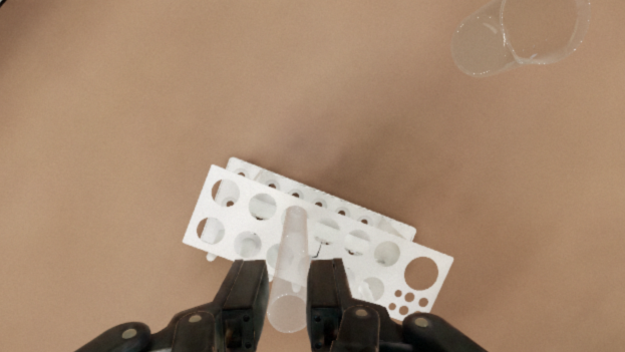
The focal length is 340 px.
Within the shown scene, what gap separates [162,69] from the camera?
0.357 metres

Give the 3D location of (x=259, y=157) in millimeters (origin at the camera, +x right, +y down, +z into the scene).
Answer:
(-58, -20, 374)

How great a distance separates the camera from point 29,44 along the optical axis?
0.341 m

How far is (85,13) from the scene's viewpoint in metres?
0.343

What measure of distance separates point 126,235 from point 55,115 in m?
0.144

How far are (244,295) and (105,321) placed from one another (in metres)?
0.346

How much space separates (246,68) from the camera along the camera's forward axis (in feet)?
1.188

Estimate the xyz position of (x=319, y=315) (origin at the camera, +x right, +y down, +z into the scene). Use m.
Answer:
(0.003, 0.051, 0.125)

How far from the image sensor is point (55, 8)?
33.8cm

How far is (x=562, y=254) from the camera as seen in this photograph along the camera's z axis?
1.353ft

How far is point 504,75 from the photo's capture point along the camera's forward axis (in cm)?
38.1

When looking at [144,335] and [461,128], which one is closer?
[144,335]

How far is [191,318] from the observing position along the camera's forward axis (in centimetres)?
11.0

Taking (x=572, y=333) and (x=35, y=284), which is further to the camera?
(x=572, y=333)

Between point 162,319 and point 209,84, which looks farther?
point 162,319

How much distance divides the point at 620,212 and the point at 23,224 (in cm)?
68.5

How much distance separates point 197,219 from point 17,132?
0.237m
